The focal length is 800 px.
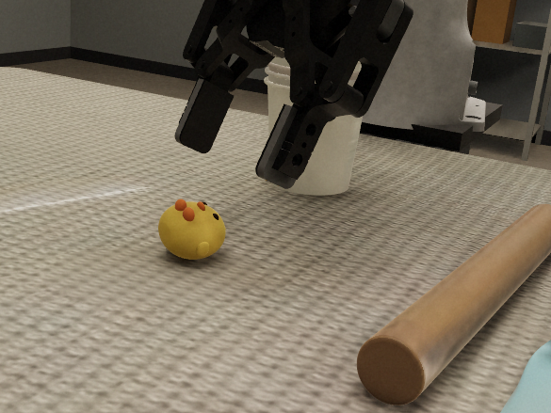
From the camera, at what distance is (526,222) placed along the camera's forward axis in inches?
17.98

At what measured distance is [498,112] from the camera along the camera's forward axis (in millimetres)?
904

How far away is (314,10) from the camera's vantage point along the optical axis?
0.40m

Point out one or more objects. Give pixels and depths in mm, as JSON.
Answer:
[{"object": "brown wooden rolling pin", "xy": [429, 333], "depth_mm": 313}, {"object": "small yellow toy", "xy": [197, 233], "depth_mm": 416}]

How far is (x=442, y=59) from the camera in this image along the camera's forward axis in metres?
0.76

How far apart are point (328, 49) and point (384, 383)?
18.5cm

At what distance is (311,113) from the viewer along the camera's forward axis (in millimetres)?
383

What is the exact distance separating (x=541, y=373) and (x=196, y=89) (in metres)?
0.23

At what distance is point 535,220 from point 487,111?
0.43 metres

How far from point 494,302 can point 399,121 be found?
411mm

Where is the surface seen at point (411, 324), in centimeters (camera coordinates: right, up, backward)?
(5.4, -4.7, -31.4)

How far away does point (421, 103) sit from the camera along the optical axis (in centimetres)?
76.2

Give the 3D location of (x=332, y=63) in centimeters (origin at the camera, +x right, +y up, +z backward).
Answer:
(2.7, 6.7, -37.2)

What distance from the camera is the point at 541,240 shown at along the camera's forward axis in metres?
0.45

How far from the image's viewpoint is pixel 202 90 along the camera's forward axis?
442mm

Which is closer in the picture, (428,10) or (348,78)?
(348,78)

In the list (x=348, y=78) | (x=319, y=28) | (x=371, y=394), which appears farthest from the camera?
(x=319, y=28)

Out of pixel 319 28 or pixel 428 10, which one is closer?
pixel 319 28
